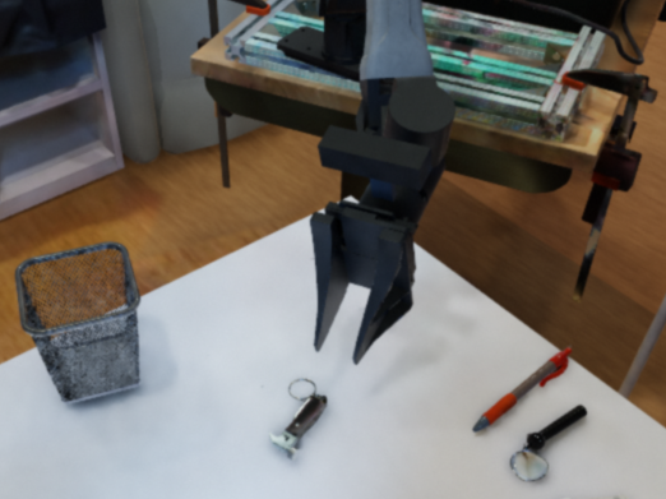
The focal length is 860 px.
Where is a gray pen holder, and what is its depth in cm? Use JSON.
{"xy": [109, 378], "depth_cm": 80.6}
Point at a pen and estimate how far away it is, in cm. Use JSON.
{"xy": [489, 411], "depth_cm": 76.5}
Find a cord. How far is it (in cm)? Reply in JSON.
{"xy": [627, 1], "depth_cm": 142.0}
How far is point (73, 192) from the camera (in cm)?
226.2
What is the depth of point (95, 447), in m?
0.750
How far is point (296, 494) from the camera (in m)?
0.714
